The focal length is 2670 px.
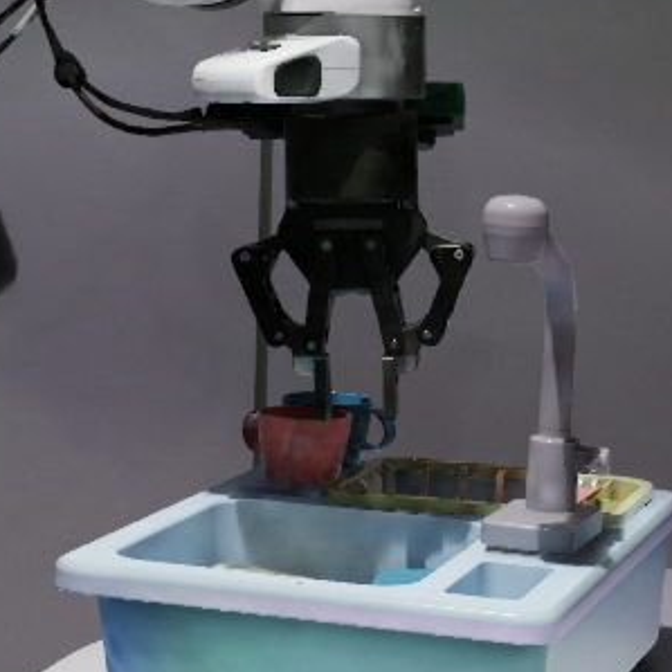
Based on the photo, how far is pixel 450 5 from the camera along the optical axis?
2182 mm

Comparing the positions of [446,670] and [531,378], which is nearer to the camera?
[446,670]

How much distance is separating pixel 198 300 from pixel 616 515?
0.74 m

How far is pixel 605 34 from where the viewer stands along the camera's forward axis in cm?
218.2

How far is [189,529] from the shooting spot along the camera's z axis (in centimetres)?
152.7

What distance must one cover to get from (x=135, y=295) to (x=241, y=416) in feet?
0.44

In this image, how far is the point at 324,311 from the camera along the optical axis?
1.49 metres

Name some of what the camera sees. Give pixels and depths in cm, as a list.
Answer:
- grey toy faucet [554, 497]: 148.7 cm
- yellow dish rack [461, 468]: 168.7 cm
- mug [300, 455]: 160.8 cm
- blue toy sink [338, 560]: 157.0 cm

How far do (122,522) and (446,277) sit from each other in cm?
81.4

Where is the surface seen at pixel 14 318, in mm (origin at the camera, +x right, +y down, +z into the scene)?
(-268, -15, 2223)

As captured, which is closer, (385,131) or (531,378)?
(385,131)

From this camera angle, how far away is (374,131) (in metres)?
1.46

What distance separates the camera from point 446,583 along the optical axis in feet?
4.49

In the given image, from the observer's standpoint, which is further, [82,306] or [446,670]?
[82,306]

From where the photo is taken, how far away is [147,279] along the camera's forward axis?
7.269ft

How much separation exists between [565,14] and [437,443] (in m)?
0.37

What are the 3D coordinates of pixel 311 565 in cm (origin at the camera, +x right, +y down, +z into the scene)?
(-1.5, 13.5, 157.5)

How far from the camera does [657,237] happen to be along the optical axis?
7.216ft
